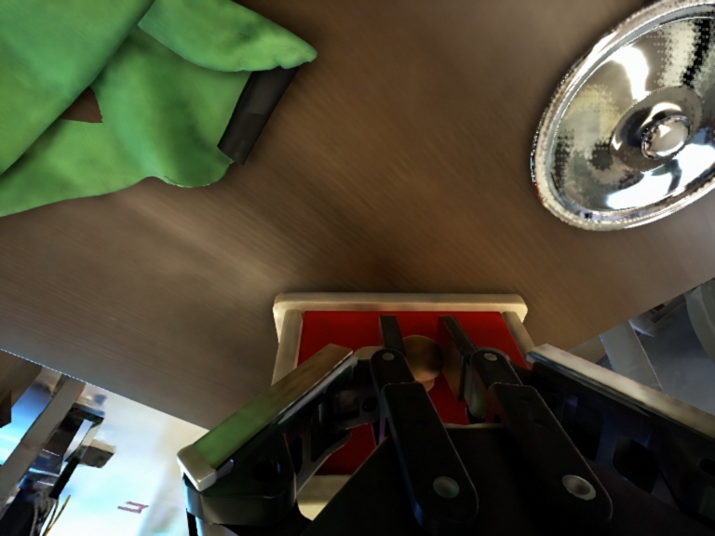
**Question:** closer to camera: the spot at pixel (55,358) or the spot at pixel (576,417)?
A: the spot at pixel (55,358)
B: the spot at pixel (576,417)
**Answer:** B

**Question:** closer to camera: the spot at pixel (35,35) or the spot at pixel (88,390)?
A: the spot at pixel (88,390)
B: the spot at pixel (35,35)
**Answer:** B

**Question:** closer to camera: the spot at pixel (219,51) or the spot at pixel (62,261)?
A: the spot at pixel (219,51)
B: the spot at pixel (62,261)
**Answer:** A

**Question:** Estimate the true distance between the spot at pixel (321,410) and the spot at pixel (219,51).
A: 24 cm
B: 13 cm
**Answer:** B

